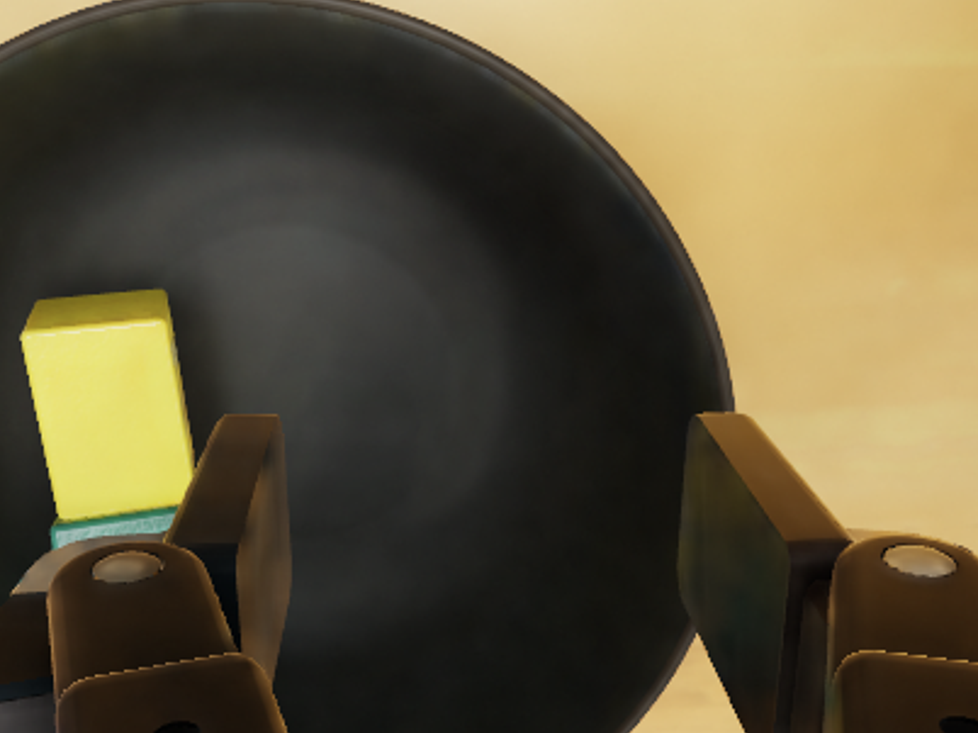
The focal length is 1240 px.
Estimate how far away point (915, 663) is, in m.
0.071
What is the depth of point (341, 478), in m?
0.285
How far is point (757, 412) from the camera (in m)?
0.287
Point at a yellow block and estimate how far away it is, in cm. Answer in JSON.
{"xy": [86, 366], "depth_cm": 24.3}
